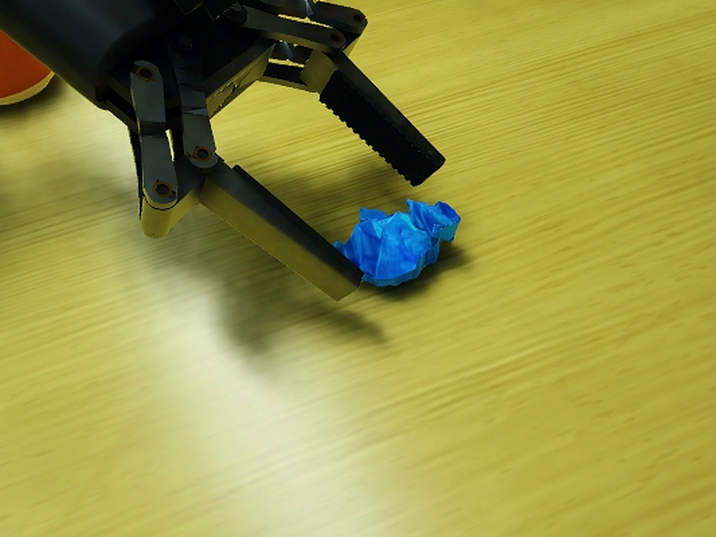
**How far away does pixel (566,329) sit from the point where this was shot, in centimetres? A rough figure will do. Tell me briefly.**
I'd say 19 centimeters.

**Depth ordering question: the blue crumpled paper at (375,243) in front of pixel (254,530) relative to the camera?**
no

**Distance of pixel (70,513) from the lens, in centimetres? A rough figure will do. Tell me briefly.**
The depth is 17 centimeters.

**ok so pixel (96,10) and pixel (215,43), which one is further away from the camera in this shot
Tell me briefly.**
That would be pixel (215,43).

**Please report the distance between the lens and pixel (609,147). [centimetres] A rough figure will do. Tell me briefly.**
26 centimeters, roughly.

